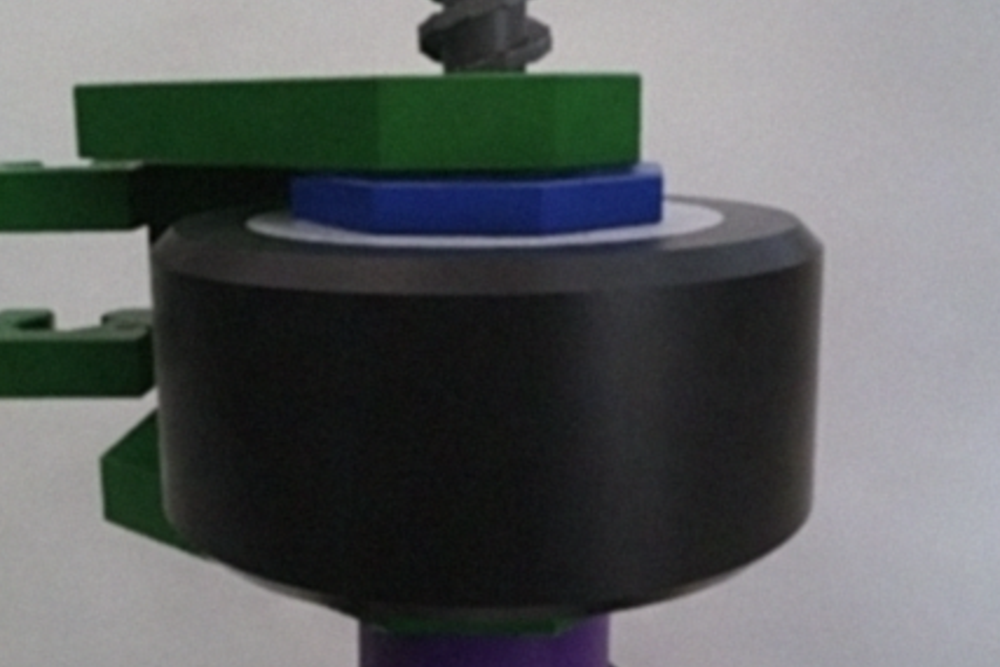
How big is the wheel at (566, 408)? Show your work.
Physical size ≈ 4.9 cm
Opposite edges: (156, 413), (816, 405)
Apparent size = √((816 - 156)² + (413 - 405)²) = 660 px
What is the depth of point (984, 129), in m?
0.327
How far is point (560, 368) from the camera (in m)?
0.075
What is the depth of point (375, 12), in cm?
39.7
